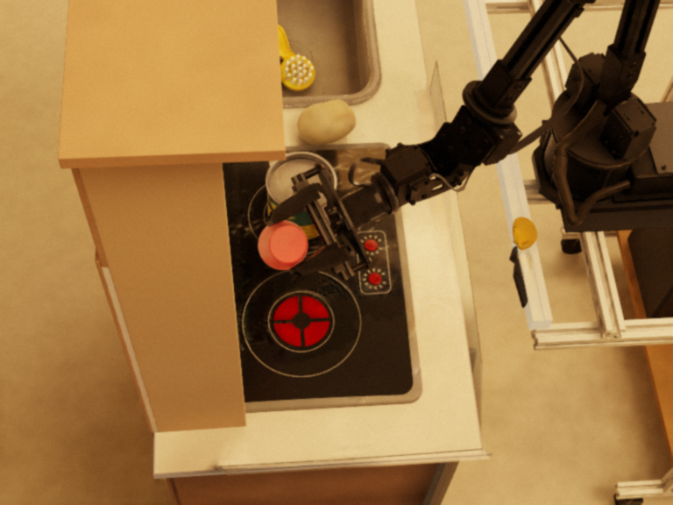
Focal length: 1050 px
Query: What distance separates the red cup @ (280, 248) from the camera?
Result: Roughly 0.867 m
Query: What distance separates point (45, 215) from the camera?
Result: Roughly 1.797 m
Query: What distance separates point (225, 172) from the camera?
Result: Roughly 1.035 m
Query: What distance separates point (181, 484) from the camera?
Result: Roughly 1.041 m
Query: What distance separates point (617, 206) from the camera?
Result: Roughly 1.067 m
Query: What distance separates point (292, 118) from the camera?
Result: Roughly 1.076 m
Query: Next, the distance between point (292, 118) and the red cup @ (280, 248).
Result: Roughly 0.248 m
